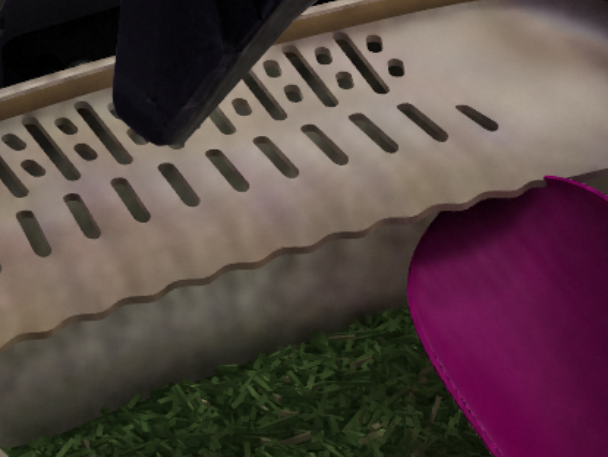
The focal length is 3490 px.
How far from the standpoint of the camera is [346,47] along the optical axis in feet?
2.678

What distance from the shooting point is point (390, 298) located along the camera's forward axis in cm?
83.9

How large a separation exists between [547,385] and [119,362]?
4.13 inches

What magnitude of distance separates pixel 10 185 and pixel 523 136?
11.6cm

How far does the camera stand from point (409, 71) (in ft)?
2.628

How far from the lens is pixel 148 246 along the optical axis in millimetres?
747

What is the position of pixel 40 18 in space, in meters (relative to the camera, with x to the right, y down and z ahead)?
(-0.072, -0.057, 0.953)

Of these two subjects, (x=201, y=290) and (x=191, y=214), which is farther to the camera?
(x=201, y=290)

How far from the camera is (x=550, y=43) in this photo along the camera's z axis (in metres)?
0.811

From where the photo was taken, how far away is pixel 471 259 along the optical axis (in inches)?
30.75

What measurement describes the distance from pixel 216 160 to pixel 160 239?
0.211 feet

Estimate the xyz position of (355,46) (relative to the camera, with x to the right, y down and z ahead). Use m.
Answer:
(0.012, -0.042, 0.809)

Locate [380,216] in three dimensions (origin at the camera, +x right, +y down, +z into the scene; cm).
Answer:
(1.7, -0.3, 76.4)

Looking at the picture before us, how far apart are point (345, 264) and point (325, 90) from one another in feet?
0.180

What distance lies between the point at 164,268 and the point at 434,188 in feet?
0.215

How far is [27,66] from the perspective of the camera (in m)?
0.924

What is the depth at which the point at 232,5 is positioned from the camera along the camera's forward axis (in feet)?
1.743

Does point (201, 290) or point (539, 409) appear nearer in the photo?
point (539, 409)

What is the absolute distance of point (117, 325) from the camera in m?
0.812

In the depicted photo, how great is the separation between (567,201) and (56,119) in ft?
0.380
